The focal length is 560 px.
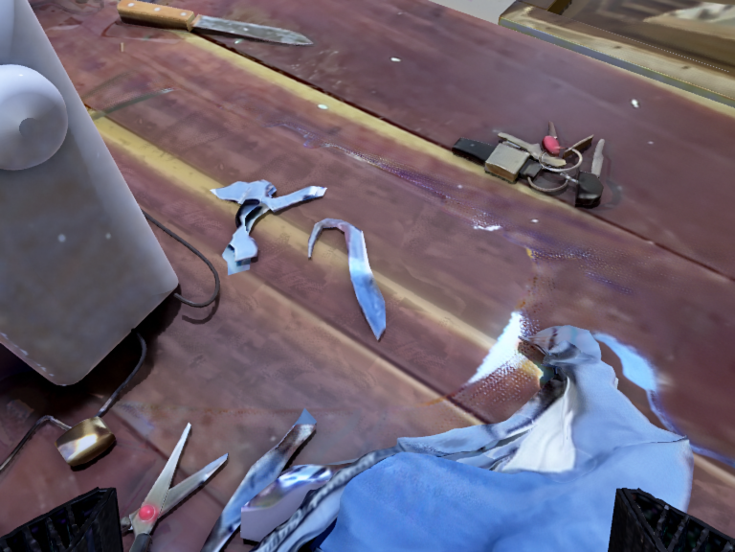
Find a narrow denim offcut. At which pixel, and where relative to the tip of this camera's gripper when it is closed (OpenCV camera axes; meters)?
(282, 453), offset (-0.056, 0.068, 0.229)

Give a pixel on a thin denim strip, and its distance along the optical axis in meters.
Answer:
(373,309), 0.440 meters

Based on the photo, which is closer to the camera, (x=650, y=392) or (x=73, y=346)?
(x=73, y=346)

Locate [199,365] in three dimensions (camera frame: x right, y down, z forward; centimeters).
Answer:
(-12.6, 6.7, 42.2)

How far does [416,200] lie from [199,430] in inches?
10.49

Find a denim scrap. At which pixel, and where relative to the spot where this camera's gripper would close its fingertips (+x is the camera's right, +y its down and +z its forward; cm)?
[254, 195], offset (-10.1, -12.3, 36.2)

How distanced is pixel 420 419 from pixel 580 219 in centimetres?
23.4

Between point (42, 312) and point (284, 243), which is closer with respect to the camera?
point (42, 312)

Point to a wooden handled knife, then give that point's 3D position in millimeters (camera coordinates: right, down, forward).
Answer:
(156, 19), at (-249, -302, 666)

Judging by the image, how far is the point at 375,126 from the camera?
570mm

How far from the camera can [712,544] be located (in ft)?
0.353

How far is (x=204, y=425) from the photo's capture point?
0.396 metres

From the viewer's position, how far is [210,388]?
16.19 inches

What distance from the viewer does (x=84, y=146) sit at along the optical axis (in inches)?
12.32

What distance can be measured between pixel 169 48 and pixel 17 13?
1.404 feet

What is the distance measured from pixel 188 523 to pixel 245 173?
1.015 ft

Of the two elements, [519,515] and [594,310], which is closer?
[519,515]

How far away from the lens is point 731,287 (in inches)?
17.81

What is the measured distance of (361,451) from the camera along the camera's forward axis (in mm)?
383

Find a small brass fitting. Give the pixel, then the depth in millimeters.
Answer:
(83,435), 375 millimeters

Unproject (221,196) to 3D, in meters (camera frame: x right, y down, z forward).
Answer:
(-0.133, -0.072, 0.516)

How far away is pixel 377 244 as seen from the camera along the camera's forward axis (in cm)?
48.4
